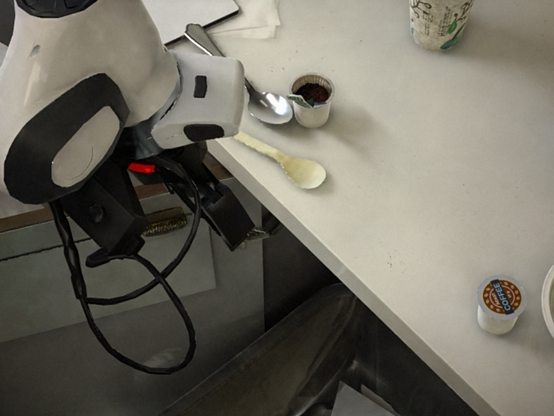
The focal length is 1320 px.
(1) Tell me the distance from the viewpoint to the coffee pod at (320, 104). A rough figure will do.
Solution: Approximately 1.4 m.
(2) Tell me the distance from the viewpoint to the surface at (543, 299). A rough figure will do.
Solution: Approximately 1.3 m.
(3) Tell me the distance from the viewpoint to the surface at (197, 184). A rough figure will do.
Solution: Approximately 1.1 m.
